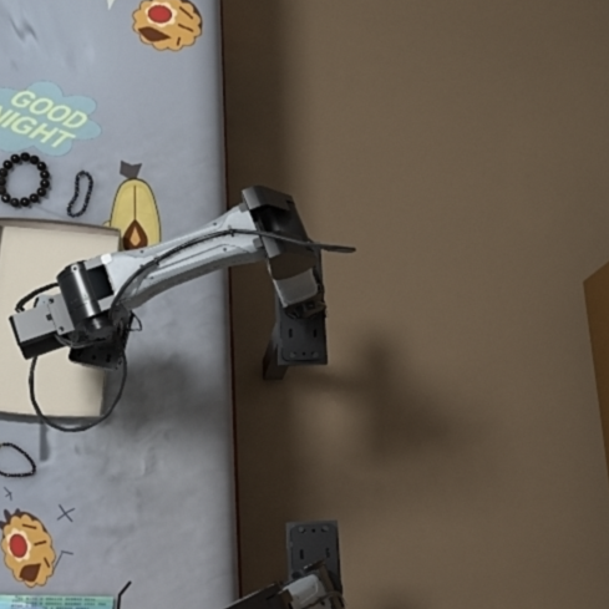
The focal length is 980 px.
Need the farther of the large black bead bracelet located at (1, 182) and point (264, 87) from the camera. Use a full sentence. When the large black bead bracelet located at (1, 182) and point (264, 87) are compared by camera distance, the farther is point (264, 87).
Determine whether point (563, 380) is positioned at a distance of less than 3 feet from the camera. no
Depth reading at point (348, 254)? Use a full sentence. Relative to the camera, point (348, 254) sits at a depth of 7.3 feet.
Which one's further back, point (421, 597) or point (542, 6)? Use a full sentence. Checking point (421, 597) against point (542, 6), the farther from the camera turns out to be point (542, 6).
